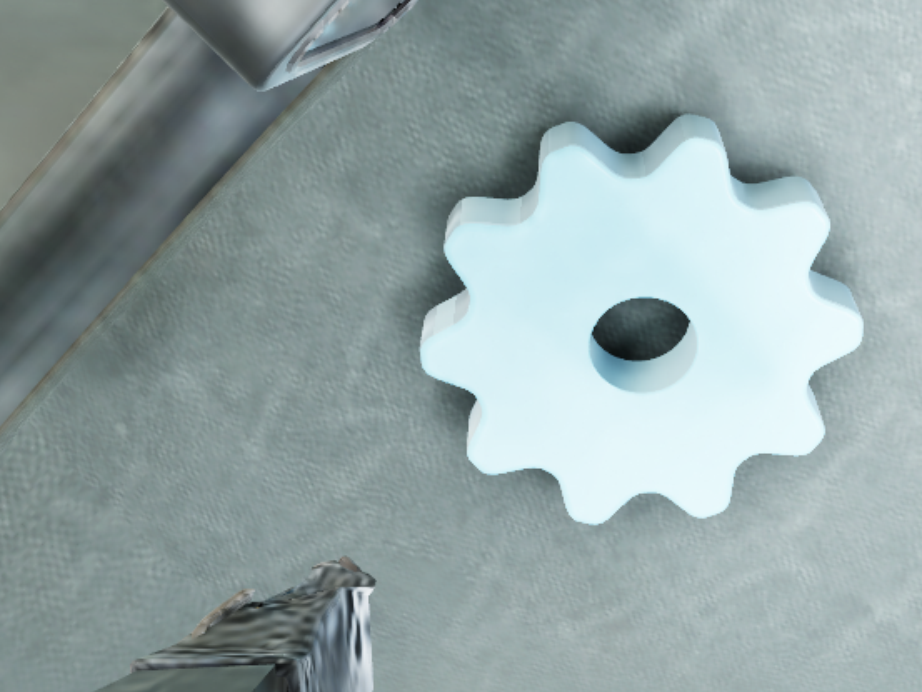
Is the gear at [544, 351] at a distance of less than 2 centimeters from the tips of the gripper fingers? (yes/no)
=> No
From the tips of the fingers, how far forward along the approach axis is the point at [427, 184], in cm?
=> 4.3 centimeters
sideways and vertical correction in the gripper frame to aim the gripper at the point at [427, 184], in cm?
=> Left by 2.8 centimeters, up by 2.5 centimeters
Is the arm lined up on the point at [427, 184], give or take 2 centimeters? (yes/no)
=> No
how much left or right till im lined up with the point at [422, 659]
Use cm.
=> Left by 3.2 centimeters
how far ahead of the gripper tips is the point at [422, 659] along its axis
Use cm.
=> 4.4 centimeters
